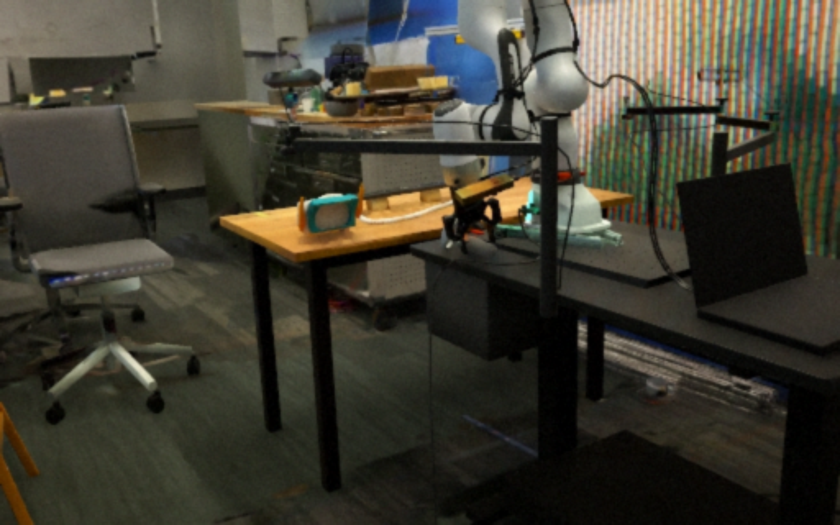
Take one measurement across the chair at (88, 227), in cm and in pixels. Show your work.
True size ≈ 105.2 cm
Edges: (65, 107), (115, 368)
Size in pixels = sqrt((115 - 65)^2 + (368 - 107)^2) = 266 px
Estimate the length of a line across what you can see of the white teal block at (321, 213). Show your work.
True size ≈ 18.9 cm
Edges: (297, 219), (362, 205)
Size in pixels = sqrt((362 - 297)^2 + (219 - 205)^2) = 66 px
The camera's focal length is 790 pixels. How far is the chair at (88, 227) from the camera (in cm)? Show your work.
Depth = focal length * true size / size in pixels = 790 * 105.2 / 266 = 312.4 cm
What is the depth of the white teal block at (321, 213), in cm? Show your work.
Depth = focal length * true size / size in pixels = 790 * 18.9 / 66 = 226.2 cm
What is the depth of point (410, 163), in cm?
342.3
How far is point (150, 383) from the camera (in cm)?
278.4
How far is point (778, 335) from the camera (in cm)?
128.6
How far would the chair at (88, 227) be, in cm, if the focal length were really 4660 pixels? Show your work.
Depth = focal length * true size / size in pixels = 4660 * 105.2 / 266 = 1843.0 cm
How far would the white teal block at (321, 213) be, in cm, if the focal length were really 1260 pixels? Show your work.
Depth = focal length * true size / size in pixels = 1260 * 18.9 / 66 = 360.8 cm
